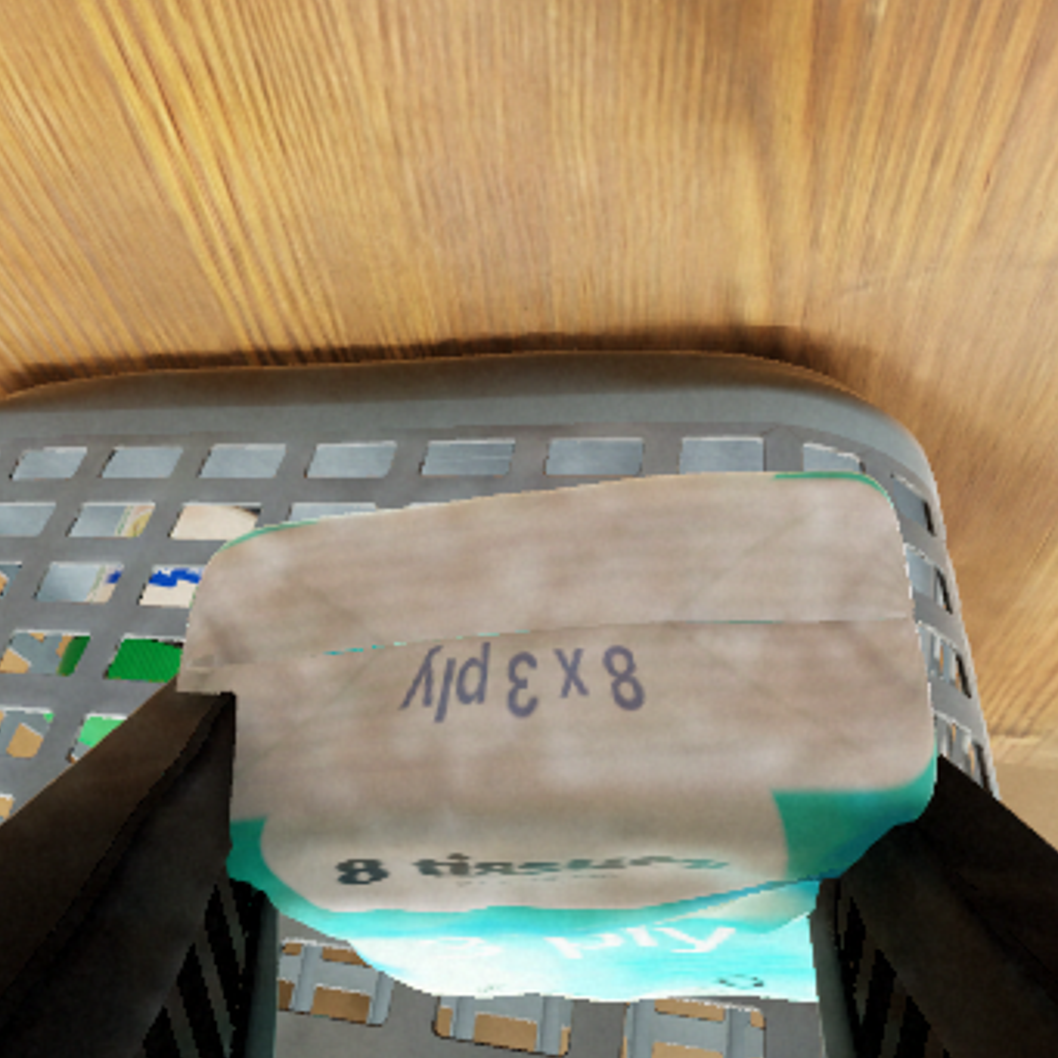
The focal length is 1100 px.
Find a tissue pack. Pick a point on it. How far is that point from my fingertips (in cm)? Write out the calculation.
Where the fingertips would meet: at (542, 722), depth ≈ 9.1 cm
Tissue pack: at (712, 634), depth ≈ 7.0 cm
Ahead = object depth - fingertip depth = 7.0 - 9.1 = -2.1 cm
Right of the fingertips ≈ 0.9 cm
Down from the fingertips ≈ -1.2 cm
Distance = √(ahead² + right² + down²) = √((-2.1)² + 0.9² + (-1.2)²) = 2.6 cm
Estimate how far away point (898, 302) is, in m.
0.305
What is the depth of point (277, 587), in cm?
7.9
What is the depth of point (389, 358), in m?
0.368
